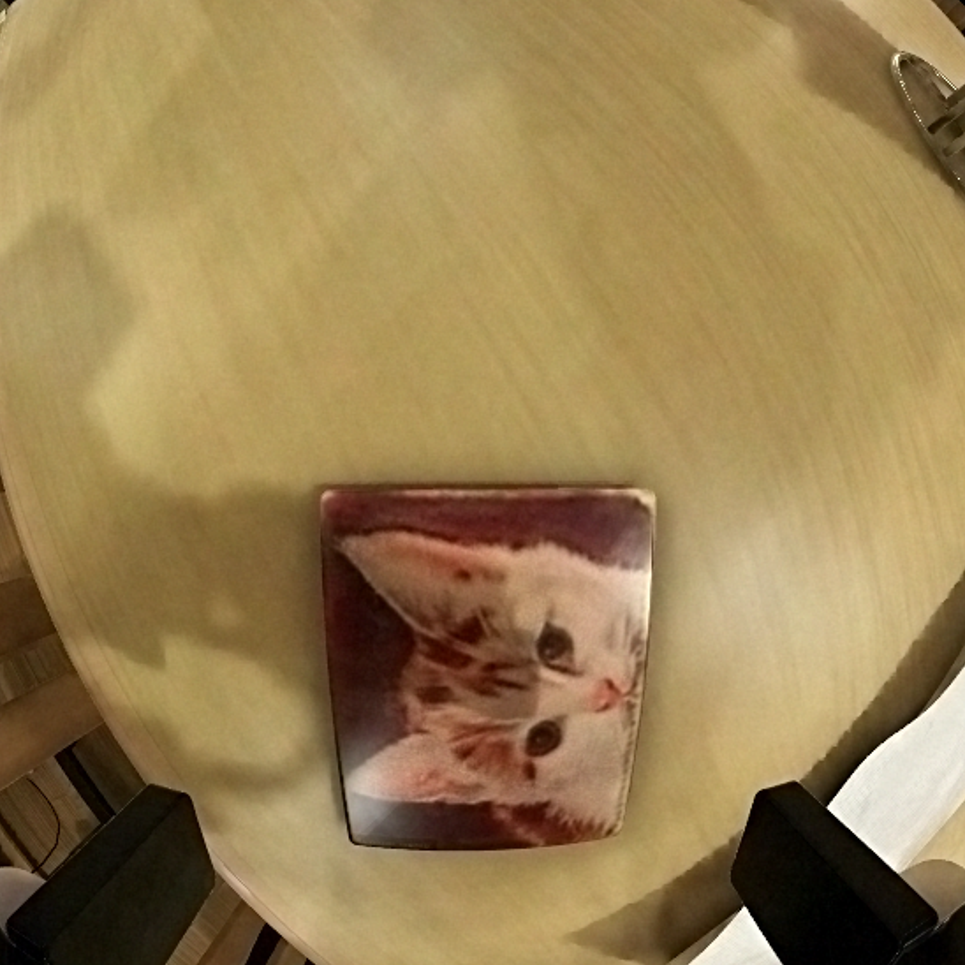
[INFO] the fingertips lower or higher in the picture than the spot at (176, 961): higher
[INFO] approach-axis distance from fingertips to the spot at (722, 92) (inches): 1.6
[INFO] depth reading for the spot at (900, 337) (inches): 4.3
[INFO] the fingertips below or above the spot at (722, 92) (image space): below
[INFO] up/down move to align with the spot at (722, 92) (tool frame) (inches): up 7.6
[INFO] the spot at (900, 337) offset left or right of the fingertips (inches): right 5.8
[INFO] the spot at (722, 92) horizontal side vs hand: right
